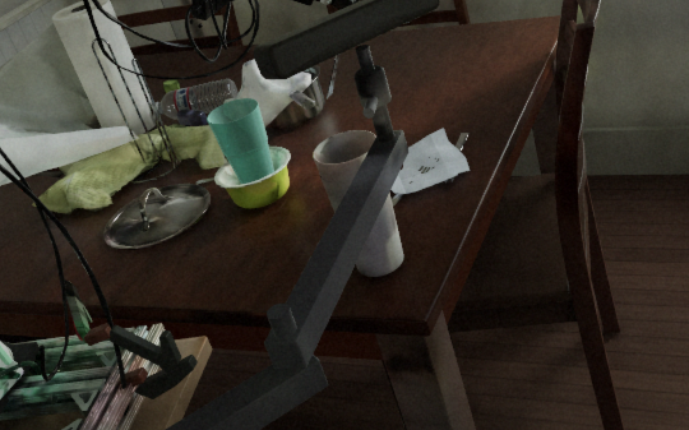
Q1. How far does the camera sit from the lime green bowl seen at (280,184)? Report lengths in feet.
A1. Around 5 ft

Q2. How far does the camera sit from the teal cup seen at (235,134)? Report lengths in feet.
A2. Around 5 ft

Q3. How far does the camera sit from the chair seen at (550,276)? Report lengths in feet.
A3. Around 5 ft

Q4. How far does the camera sit from the spot at pixel (419,411)? Report lengths in feet.
A4. Around 4 ft

Q5. How far does the camera sit from the spot at pixel (662,294)? Report lengths in feet.
A5. Around 7 ft

Q6. How far does the camera sit from the spot at pixel (644,22)? Report lengths in feet.
A6. Around 8 ft

Q7. Camera distance of the spot at pixel (120,51)? Report lengths in feet.
A7. Around 6 ft

Q8. How long would a straight line from the spot at pixel (232,357) to the chair seen at (550,276) be? Report lengths in feet.
A8. Around 4 ft

